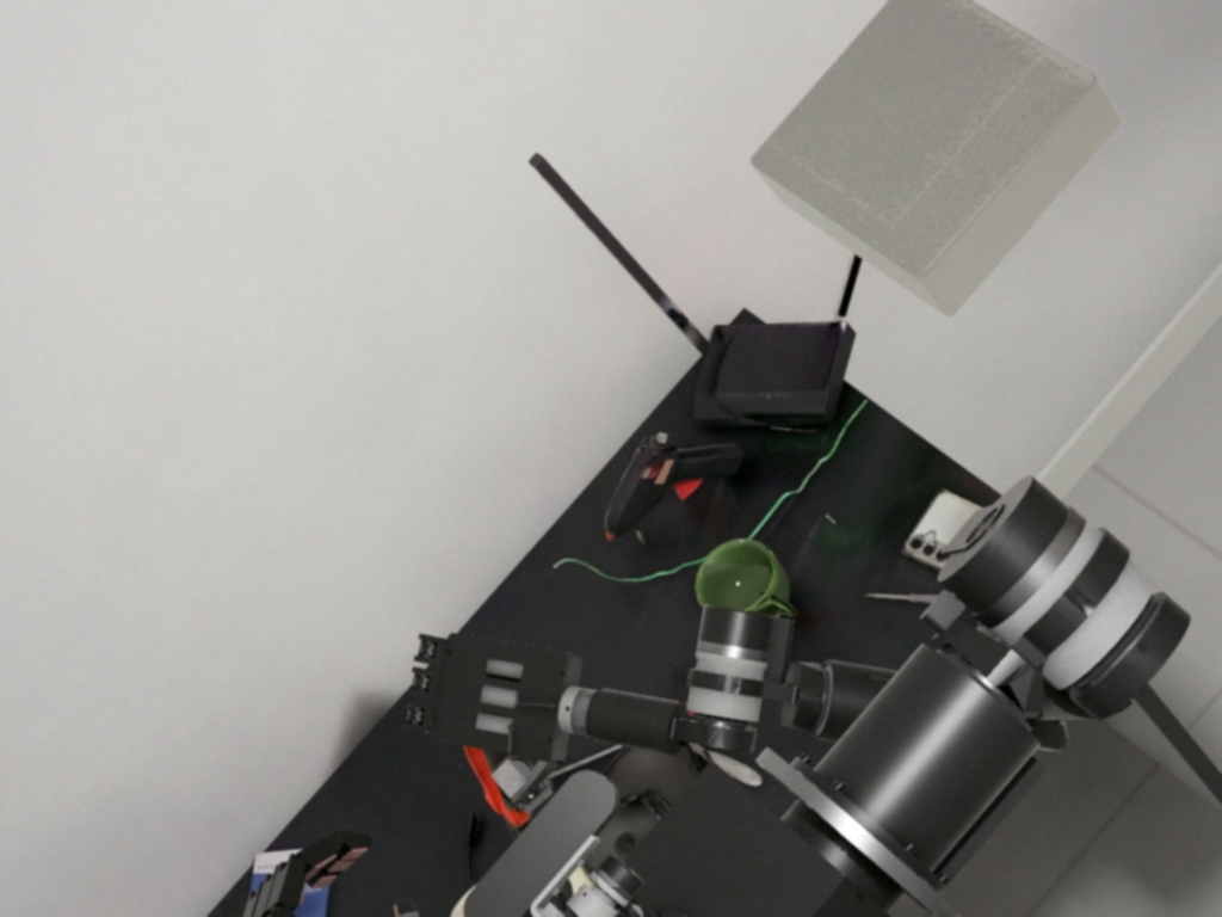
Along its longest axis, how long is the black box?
17 centimeters
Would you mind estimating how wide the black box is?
12 centimeters
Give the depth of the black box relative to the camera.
384 centimeters
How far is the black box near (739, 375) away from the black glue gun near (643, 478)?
19 centimeters
